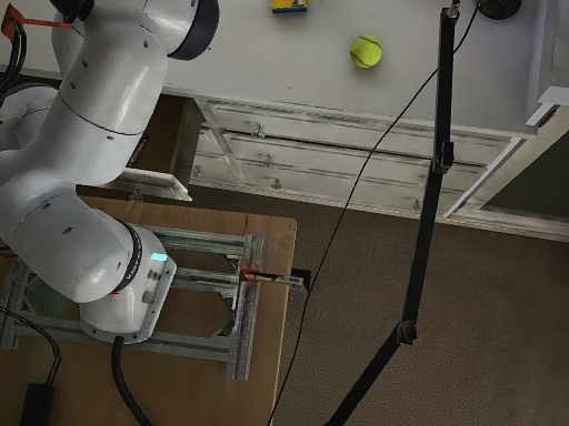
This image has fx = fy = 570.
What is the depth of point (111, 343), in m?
1.076
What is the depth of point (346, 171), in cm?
154.3
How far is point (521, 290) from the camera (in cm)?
186.0
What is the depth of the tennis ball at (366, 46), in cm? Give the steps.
True size ≈ 6.2 cm
Edges: (366, 34), (366, 67)
Apparent size = 67 - 34 = 33 px
Depth = focal length * true size / apparent size = 570 * 6.2 / 33 = 107.1 cm
